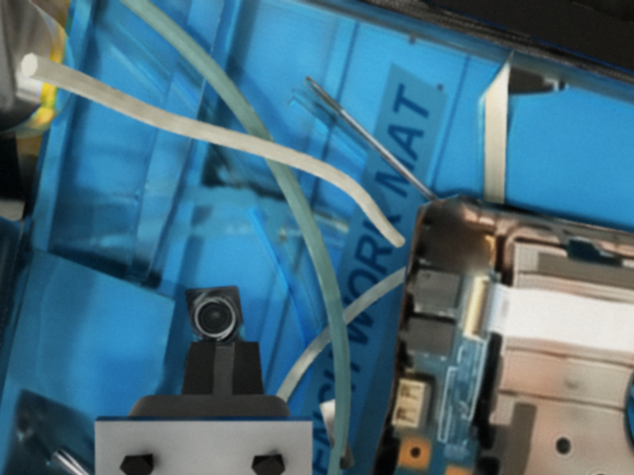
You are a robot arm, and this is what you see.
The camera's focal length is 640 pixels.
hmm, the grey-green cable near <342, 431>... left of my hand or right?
right
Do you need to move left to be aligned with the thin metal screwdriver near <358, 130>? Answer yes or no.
no
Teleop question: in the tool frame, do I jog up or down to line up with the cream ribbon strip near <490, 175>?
up
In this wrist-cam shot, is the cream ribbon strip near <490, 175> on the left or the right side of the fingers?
right
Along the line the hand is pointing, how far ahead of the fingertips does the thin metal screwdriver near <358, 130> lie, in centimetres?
6.2
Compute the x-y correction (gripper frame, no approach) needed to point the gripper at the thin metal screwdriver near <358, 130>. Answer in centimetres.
right 4.1 and up 5.2
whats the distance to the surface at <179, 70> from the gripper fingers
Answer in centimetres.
9.5
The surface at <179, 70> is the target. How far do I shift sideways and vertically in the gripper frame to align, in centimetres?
left 1.4 and up 7.1
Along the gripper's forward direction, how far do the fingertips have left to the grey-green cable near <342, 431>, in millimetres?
25
